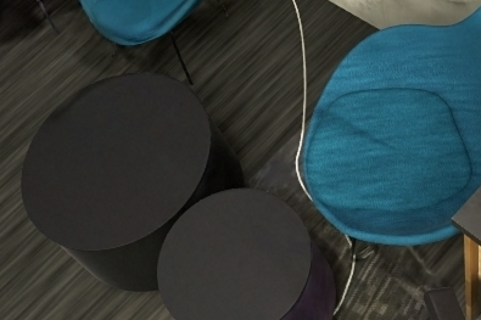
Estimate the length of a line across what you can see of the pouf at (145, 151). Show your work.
Real span ≈ 72.1 cm
Edges: (64, 249), (194, 93)
Span in pixels = √((194 - 64)² + (249 - 93)²) = 203 px
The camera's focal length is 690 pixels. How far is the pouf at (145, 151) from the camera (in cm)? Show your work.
Distance = focal length × real span / span in pixels = 690 × 72.1 / 203 = 245.1 cm
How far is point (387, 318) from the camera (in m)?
2.364
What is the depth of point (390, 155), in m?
2.242
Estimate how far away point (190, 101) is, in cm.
253.7
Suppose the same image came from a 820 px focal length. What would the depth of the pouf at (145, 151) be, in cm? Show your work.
Distance = focal length × real span / span in pixels = 820 × 72.1 / 203 = 291.2 cm
